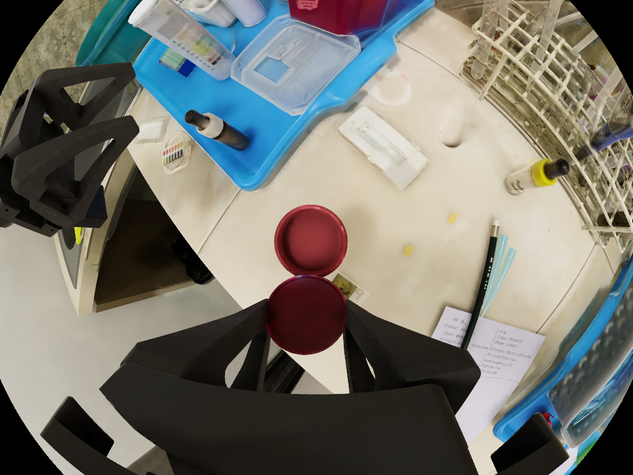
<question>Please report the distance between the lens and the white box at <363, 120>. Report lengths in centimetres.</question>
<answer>About 18.8 cm</answer>
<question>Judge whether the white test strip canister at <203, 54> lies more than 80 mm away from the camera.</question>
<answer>Yes</answer>
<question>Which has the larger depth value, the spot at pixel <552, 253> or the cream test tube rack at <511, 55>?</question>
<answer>The spot at pixel <552, 253></answer>
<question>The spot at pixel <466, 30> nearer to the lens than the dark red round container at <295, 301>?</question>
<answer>No</answer>
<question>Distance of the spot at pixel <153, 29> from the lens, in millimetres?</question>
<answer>About 121 mm</answer>
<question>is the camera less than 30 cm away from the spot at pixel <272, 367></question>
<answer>No</answer>
